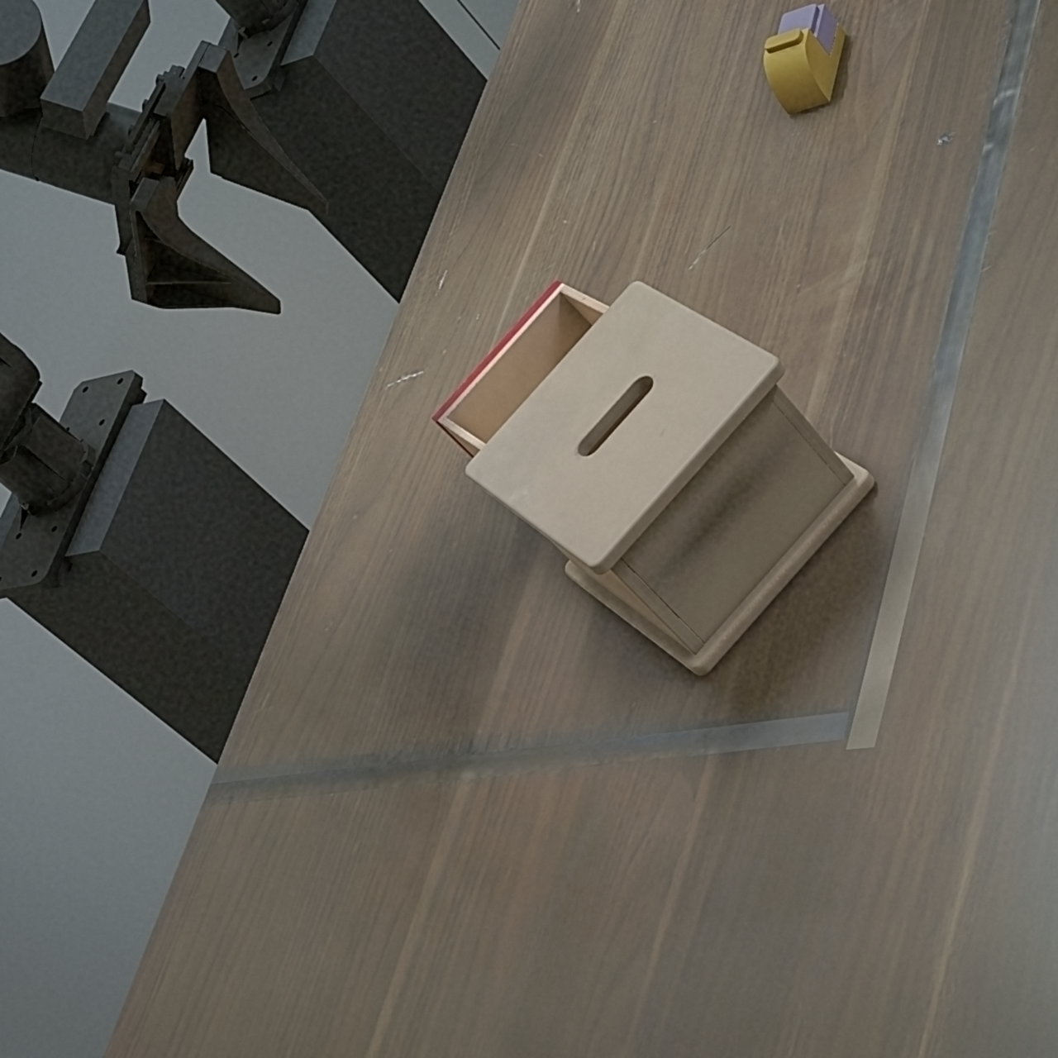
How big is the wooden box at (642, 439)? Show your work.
Real size: about 18.3 cm
Opposite edges: (558, 363), (794, 576)
Size in pixels = sqrt((794 - 558)^2 + (576 - 363)^2) = 318 px
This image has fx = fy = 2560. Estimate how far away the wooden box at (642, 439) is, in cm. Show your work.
Distance = focal length * real size / size in pixels = 2560 * 18.3 / 318 = 147.3 cm
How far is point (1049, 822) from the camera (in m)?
1.22
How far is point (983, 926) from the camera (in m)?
1.21
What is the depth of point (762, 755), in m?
1.35
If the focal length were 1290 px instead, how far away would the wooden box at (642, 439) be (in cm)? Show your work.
Distance = focal length * real size / size in pixels = 1290 * 18.3 / 318 = 74.2 cm
